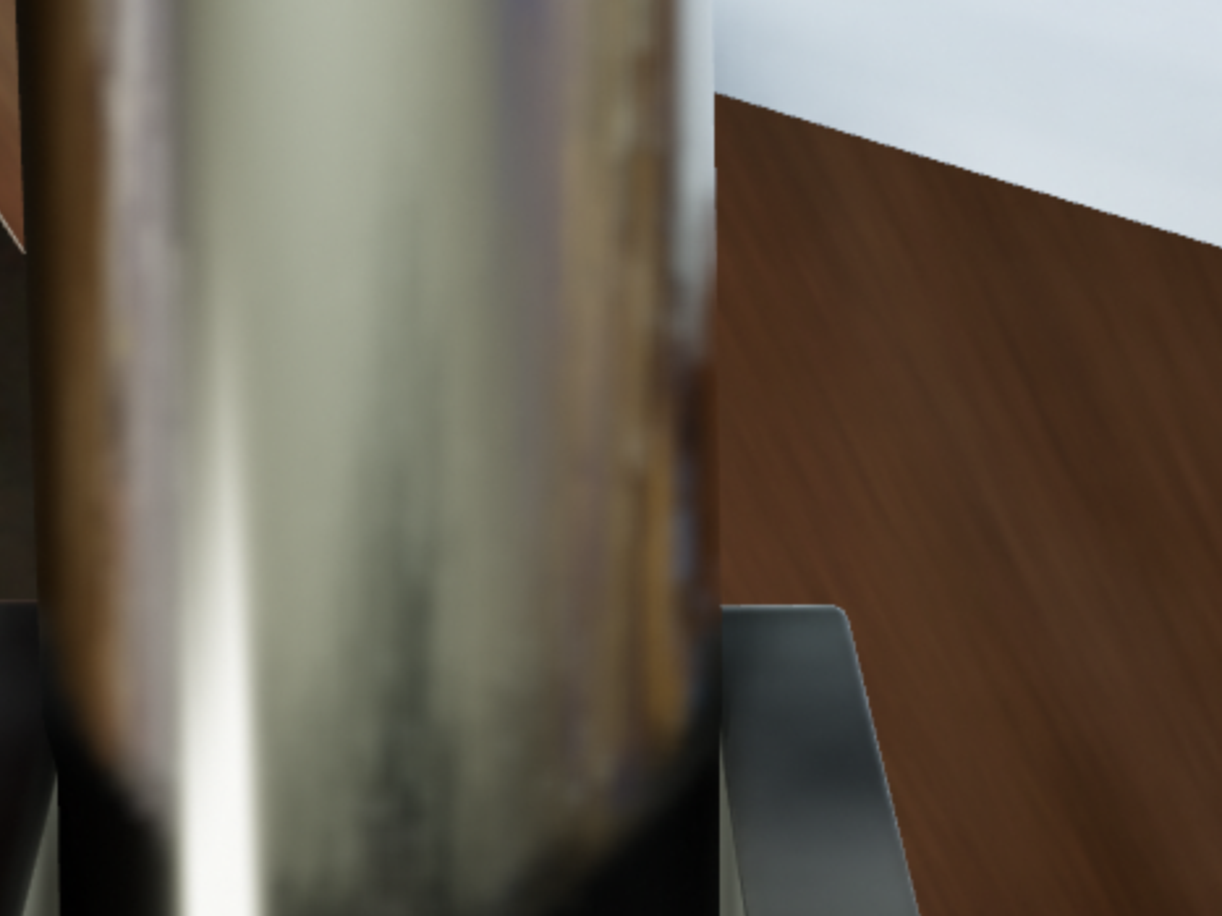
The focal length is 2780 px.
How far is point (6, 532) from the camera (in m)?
0.83
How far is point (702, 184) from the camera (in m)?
0.12
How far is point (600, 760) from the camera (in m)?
0.12
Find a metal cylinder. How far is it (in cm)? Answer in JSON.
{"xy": [257, 386], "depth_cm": 11.3}
